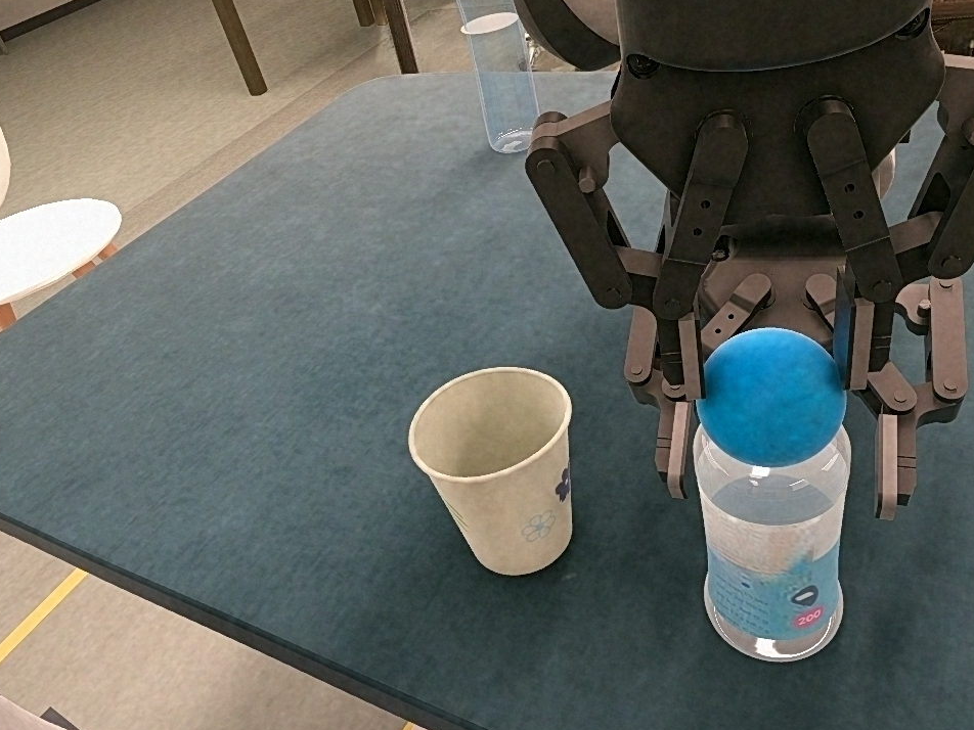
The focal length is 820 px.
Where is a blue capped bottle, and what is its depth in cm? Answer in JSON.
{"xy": [769, 517], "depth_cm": 28.7}
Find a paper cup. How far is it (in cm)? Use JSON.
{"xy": [481, 452], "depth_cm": 42.7}
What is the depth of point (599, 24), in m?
0.407
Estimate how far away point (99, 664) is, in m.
1.363
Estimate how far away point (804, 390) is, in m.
0.265
